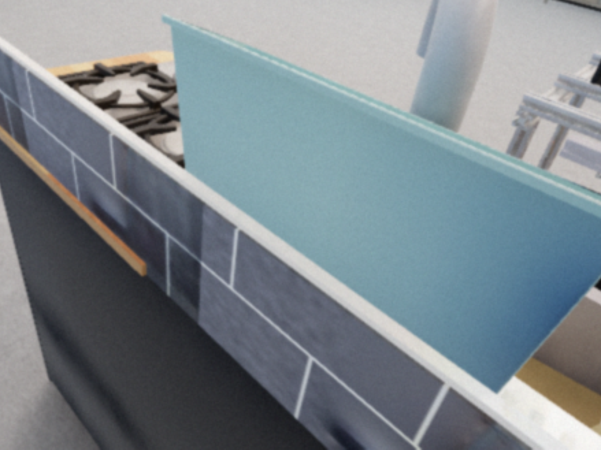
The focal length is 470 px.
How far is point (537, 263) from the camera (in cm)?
15.2
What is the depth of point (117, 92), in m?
0.513
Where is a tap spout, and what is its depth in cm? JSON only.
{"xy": [457, 25], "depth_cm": 20.7}
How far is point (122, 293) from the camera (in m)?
0.425
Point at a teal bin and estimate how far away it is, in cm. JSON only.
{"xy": [319, 155], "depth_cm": 20.0}
